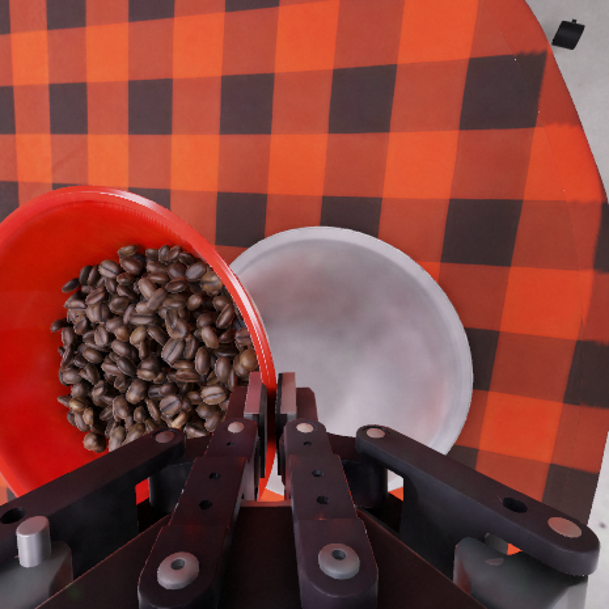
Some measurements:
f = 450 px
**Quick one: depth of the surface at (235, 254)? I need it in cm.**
33.1 cm

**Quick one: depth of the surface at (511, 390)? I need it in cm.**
29.1 cm

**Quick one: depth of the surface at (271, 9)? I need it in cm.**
28.0 cm

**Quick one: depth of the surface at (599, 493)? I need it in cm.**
101.4 cm

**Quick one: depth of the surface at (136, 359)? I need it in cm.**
21.6 cm

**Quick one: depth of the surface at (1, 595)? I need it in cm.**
8.2 cm

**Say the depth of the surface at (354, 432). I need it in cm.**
24.8 cm

